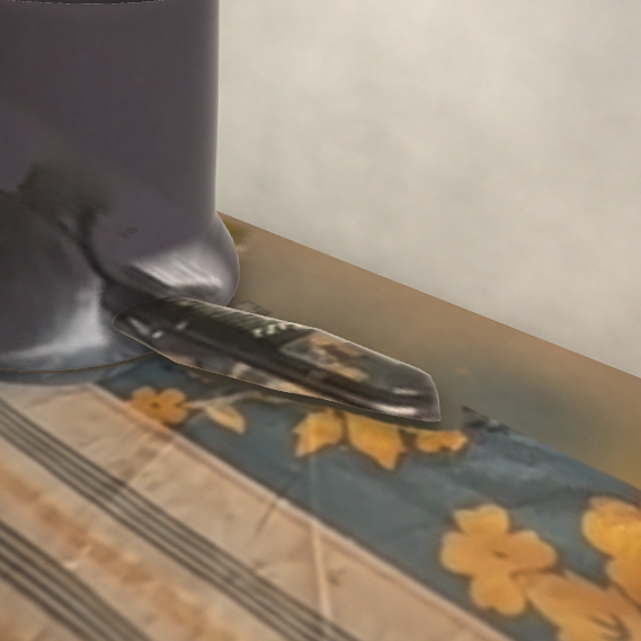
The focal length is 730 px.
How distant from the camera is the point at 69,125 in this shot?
9.45 inches

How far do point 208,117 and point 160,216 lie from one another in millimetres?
44

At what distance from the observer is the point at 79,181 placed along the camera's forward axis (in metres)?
0.25

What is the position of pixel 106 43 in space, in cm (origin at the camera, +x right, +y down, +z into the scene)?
(-6.7, -8.7, 23.2)

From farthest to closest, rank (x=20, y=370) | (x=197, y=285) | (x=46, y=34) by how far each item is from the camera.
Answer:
(x=197, y=285) > (x=20, y=370) > (x=46, y=34)

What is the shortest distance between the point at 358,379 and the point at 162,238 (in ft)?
0.31

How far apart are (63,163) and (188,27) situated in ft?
0.21

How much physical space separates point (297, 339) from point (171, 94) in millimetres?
99

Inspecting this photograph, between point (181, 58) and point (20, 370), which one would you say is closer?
point (181, 58)

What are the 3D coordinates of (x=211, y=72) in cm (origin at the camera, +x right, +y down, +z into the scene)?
(-4.1, -9.4, 27.7)

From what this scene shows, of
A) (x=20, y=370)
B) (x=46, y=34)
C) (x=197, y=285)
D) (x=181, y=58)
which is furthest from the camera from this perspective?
(x=197, y=285)

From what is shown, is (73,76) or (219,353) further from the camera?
(219,353)

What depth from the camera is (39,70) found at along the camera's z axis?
0.23 metres

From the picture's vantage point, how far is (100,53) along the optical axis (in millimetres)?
232

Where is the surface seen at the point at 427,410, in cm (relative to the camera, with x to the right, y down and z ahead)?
(3.8, 3.2, 25.8)

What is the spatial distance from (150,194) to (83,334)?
0.06 metres

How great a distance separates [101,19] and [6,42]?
0.03m

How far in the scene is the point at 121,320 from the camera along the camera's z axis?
27.7 cm

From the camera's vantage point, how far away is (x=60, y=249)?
263mm

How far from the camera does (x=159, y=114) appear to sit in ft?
0.84

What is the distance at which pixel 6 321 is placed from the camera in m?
0.27

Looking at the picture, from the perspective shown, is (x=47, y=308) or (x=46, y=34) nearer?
(x=46, y=34)

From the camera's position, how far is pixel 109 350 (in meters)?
0.28
